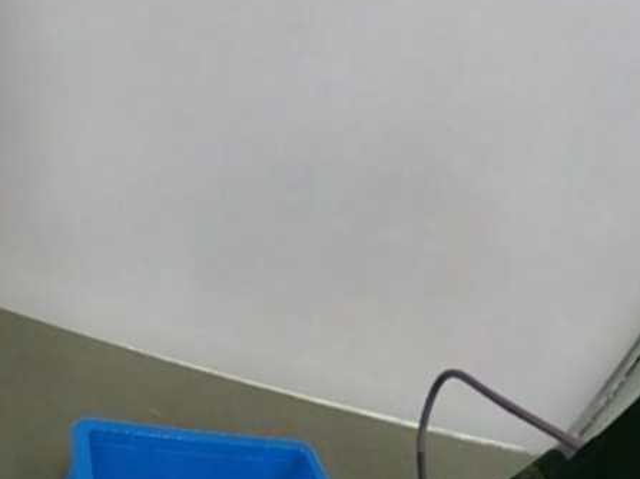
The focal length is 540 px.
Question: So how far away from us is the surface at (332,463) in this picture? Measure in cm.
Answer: 55.7 cm

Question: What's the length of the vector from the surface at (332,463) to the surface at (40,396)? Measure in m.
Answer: 0.315 m

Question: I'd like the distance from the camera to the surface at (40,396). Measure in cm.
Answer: 43.6 cm

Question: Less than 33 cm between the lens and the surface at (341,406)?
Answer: No

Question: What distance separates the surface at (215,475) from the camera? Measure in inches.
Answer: 15.7 in

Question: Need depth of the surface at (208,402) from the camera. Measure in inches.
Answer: 21.7 in

